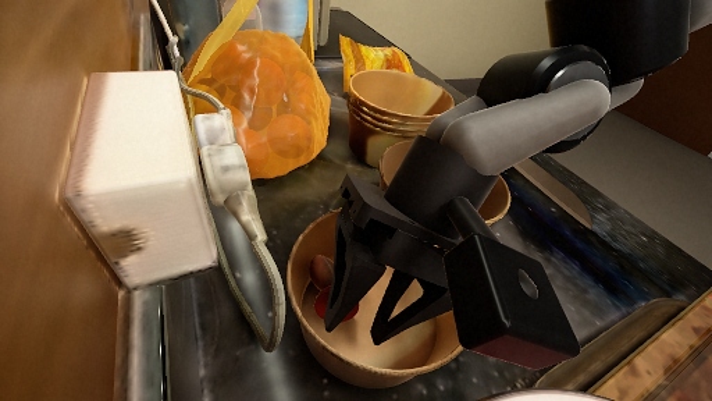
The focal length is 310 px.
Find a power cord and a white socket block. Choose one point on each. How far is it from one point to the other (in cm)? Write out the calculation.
Power cord: pixel (270, 272), depth ≈ 15.5 cm
White socket block: pixel (142, 227), depth ≈ 13.7 cm
Offset across the image ≈ 5.7 cm
Depth offset = 15.5 - 13.7 = 1.8 cm
Straight-line distance = sqrt(offset across the image^2 + depth offset^2) = sqrt(5.7^2 + 1.8^2) = 6.0 cm
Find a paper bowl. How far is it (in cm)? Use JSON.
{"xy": [371, 95], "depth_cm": 47.2}
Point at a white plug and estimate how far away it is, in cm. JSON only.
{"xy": [237, 184], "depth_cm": 17.0}
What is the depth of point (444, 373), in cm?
24.2
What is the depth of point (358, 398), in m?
0.221
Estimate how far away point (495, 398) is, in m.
0.128
